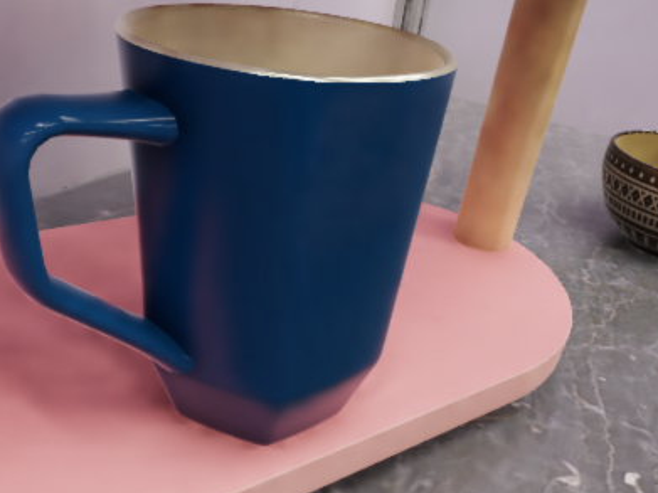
Question: Where along the depth axis is the dark blue mug @ (273, 179), counting from the camera?
[A] 25.7 centimeters [B] 14.1 centimeters [C] 46.8 centimeters
Answer: [B] 14.1 centimeters

Question: Let me check the distance from the point at (258, 108) to the dark blue mug @ (273, 179).
[A] 5.4 centimeters [B] 10.2 centimeters [C] 2.9 centimeters [D] 1.5 centimeters
Answer: [D] 1.5 centimeters

Question: From where the camera is, is the point at (596, 239) the more distant one compared to the point at (258, 108)?
[A] No [B] Yes
Answer: [B] Yes

Question: What is the distance between the point at (648, 239) and the point at (108, 121), measured point to point?
[A] 37.4 centimeters [B] 53.2 centimeters
Answer: [A] 37.4 centimeters

